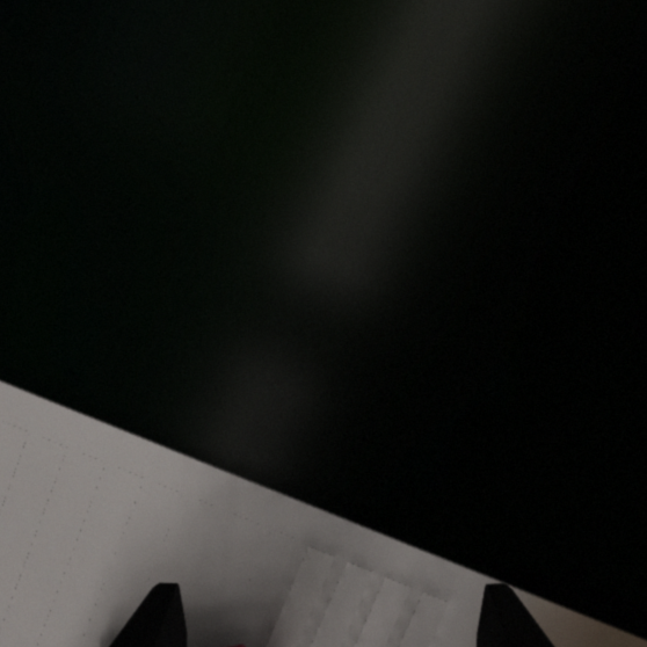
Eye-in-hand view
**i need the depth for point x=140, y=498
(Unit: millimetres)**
roughly 155 millimeters

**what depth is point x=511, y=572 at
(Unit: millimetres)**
roughly 157 millimeters

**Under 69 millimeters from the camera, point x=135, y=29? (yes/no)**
no

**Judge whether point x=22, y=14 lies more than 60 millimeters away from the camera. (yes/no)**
yes

